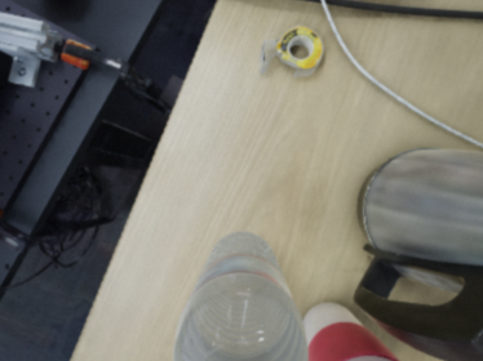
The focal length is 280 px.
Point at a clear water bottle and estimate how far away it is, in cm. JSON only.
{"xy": [244, 331], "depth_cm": 11.4}
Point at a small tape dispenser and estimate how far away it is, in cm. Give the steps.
Location: (298, 35)
Endpoints: (262, 48), (322, 52)
Size in pixels = sqrt((322 - 262)**2 + (52 - 48)**2) = 60 px
True size ~ 7.1 cm
Distance = focal length * true size / size in pixels = 280 * 7.1 / 60 = 33.1 cm
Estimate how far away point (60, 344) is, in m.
1.166
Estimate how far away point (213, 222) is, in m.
0.349
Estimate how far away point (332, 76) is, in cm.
35.2
